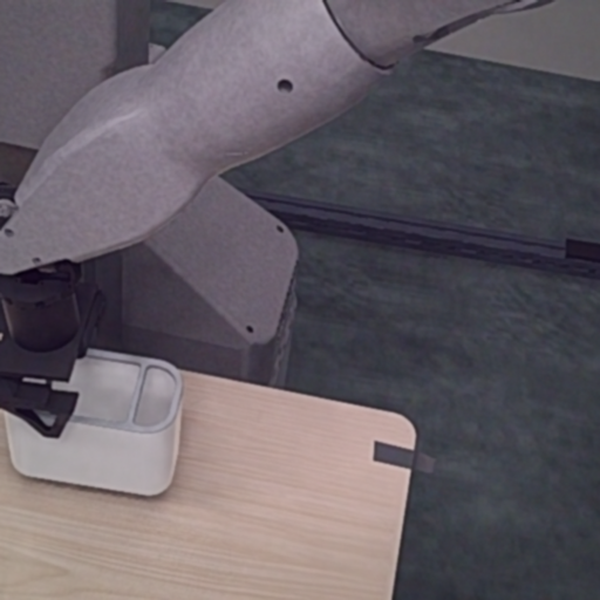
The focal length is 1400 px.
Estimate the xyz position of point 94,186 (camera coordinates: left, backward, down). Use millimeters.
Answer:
(144, -980, -79)

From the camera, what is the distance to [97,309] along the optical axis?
3.937ft

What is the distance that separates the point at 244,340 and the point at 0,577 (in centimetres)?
60.3

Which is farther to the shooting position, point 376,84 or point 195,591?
point 195,591

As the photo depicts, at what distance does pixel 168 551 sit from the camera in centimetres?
125.8

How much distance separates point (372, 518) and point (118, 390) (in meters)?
0.262

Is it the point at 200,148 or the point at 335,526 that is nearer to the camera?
the point at 200,148

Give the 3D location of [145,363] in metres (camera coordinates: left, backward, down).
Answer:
(0.135, -1.231, 0.056)

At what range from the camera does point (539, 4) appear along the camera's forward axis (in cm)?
86.3

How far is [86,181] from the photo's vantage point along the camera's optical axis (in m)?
0.978

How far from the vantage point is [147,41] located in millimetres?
1394

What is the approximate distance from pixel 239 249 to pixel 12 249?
2.643ft

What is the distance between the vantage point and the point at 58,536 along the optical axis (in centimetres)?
125.7

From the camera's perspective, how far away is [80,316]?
1.163m

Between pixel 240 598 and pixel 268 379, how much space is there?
0.641 m

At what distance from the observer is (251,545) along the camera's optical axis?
1270 millimetres

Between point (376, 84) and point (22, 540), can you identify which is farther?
point (22, 540)
